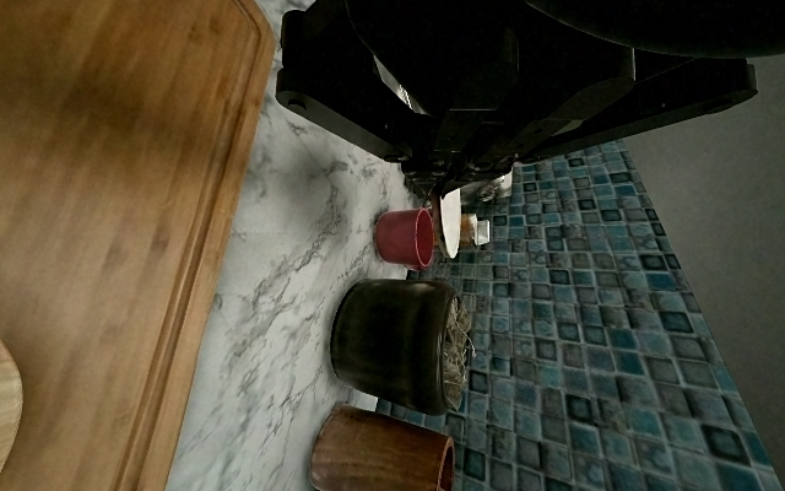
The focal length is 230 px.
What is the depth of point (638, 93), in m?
0.071
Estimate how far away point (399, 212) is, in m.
0.397
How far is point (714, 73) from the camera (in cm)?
6.2
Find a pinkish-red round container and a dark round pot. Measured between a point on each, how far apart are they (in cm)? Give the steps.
Pinkish-red round container: pixel (405, 230), depth ≈ 36.9 cm
Dark round pot: pixel (382, 313), depth ≈ 27.8 cm
Difference in the image plane ≈ 11.3 cm
Depth difference = 36.9 - 27.8 = 9.1 cm
Distance = √(difference in the image plane² + depth difference²) = √(11.3² + 9.1²) = 14.5 cm
